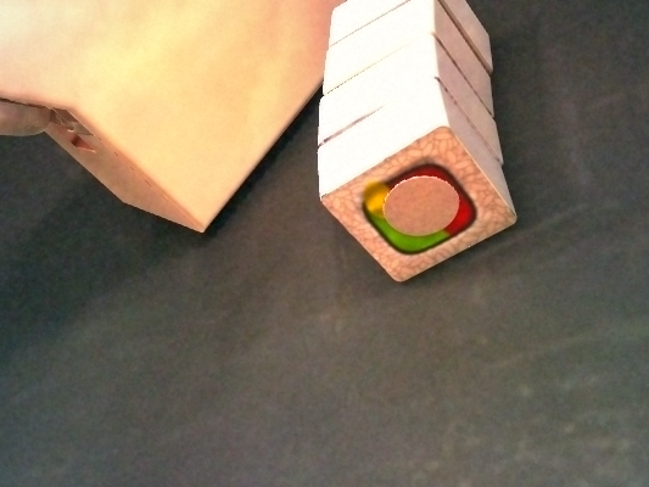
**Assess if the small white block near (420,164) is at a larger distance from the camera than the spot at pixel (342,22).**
no

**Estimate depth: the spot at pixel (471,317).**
221 millimetres

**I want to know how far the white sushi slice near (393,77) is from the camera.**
239 millimetres

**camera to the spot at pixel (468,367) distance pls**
212 millimetres

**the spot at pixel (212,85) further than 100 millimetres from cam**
yes

